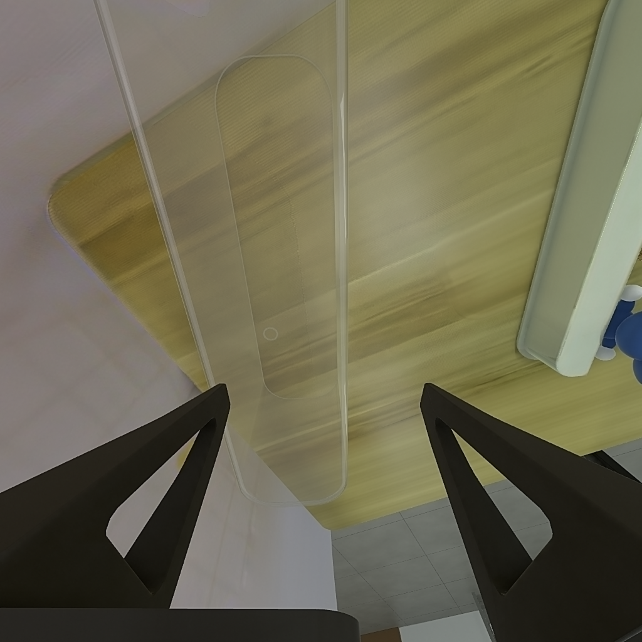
From the camera's perspective on the wrist, up or down to point at the surface at (x=627, y=214)? Answer in a sentence.
To face the surface at (x=627, y=214) head-on, the arm should shift in its camera frame up.
The surface at (x=542, y=308) within 0.38 m of the fingers' ends?
Yes.
Robot self-check: advance 0.09 m in gripper direction; still short of the surface at (x=574, y=375)?
Yes.
Do we move right or left to line up with the surface at (x=574, y=375)? Answer in a sentence.
To line up with the surface at (x=574, y=375), the gripper must shift right.
Along the gripper's forward direction, how far do the fingertips have left to the surface at (x=627, y=214) in metres? A rough figure will do. Answer in a sentence.
The approach depth from the fingertips to the surface at (x=627, y=214) is about 0.12 m.
Is the gripper more to the left than the surface at (x=627, y=214) is?
Yes.
